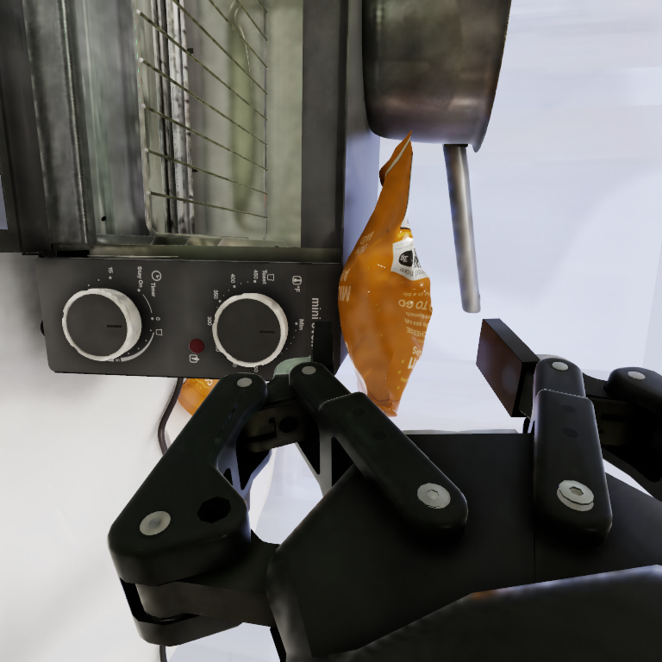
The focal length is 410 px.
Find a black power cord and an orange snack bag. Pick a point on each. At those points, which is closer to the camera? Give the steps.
Black power cord: pixel (174, 398), depth ≈ 43.3 cm
Orange snack bag: pixel (388, 327), depth ≈ 19.9 cm
Depths: 19.9 < 43.3
Closer: orange snack bag
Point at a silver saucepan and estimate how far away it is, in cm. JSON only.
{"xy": [458, 43], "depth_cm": 23.2}
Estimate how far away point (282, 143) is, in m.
0.440
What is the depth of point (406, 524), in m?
0.071
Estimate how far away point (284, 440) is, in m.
0.118
